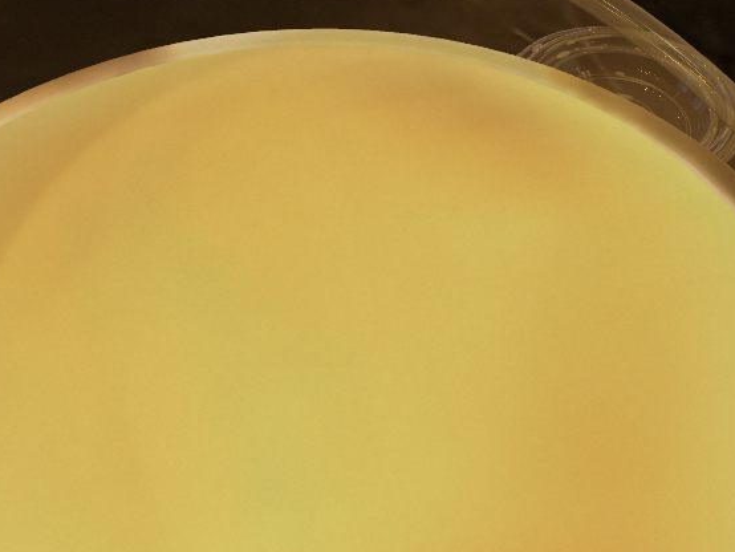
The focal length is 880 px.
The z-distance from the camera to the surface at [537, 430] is 3 inches.
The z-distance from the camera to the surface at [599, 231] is 3 inches.
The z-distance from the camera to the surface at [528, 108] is 4 inches.
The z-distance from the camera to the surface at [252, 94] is 4 inches.
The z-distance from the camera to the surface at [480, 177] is 4 inches.
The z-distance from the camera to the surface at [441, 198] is 3 inches.
